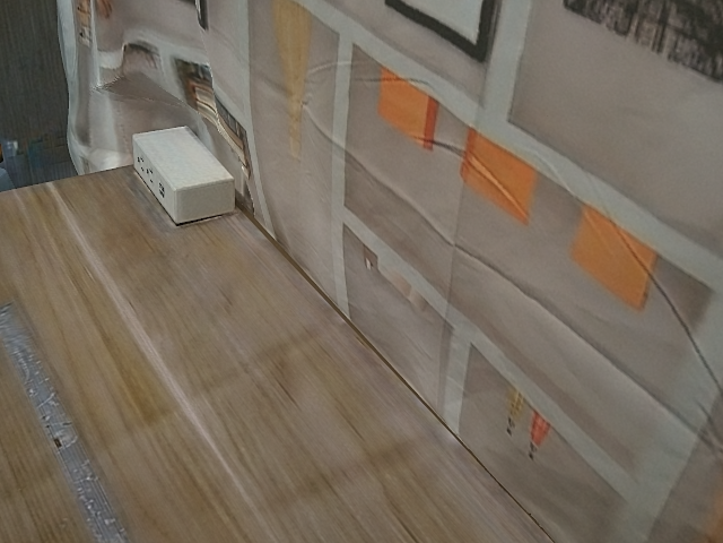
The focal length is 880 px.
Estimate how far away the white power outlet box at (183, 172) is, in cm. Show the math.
Real size ≈ 8.1 cm
Opposite edges: (153, 195), (211, 152)
Size in the image = √((211 - 153)² + (195 - 152)²) = 72 px
Depth = focal length · real size / size in the image = 880 · 8.1 / 72 = 99.0 cm
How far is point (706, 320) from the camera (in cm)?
44.3
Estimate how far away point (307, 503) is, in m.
0.654
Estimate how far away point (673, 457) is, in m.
0.490
